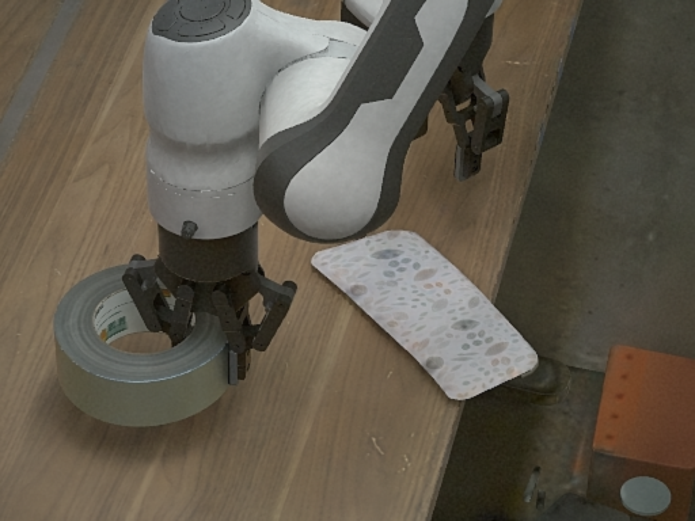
The straight-line distance between the surface at (103, 448) and the surface at (436, 423) is 1 foot.
The surface at (474, 517) sits 10 feet from the camera.
The surface at (646, 415) appears at a camera distance of 10 feet.
The surface at (341, 162) lies at roughly 6 feet from the camera.
In camera coordinates, the surface at (231, 84) has a depth of 6 feet.
The camera's distance to the surface at (436, 423) comes out to 7 feet.
The estimated depth of the surface at (407, 395) from the camera is 7 feet.
